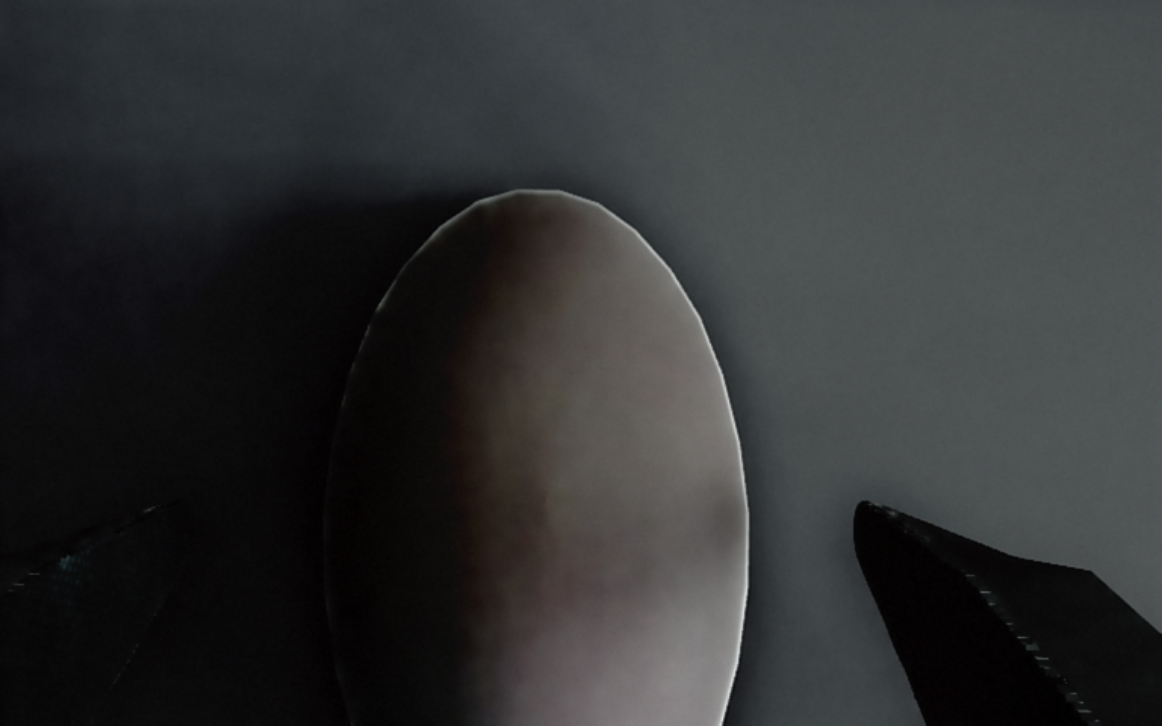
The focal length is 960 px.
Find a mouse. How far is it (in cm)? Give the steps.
Location: (507, 398)
Edges: (329, 457), (741, 457)
Size in the image = 741 - 329 = 412 px
Real size ≈ 5.4 cm
Depth = focal length · real size / size in the image = 960 · 5.4 / 412 = 12.6 cm
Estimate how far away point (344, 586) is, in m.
0.120
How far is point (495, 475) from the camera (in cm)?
11.4
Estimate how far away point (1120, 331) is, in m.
0.155
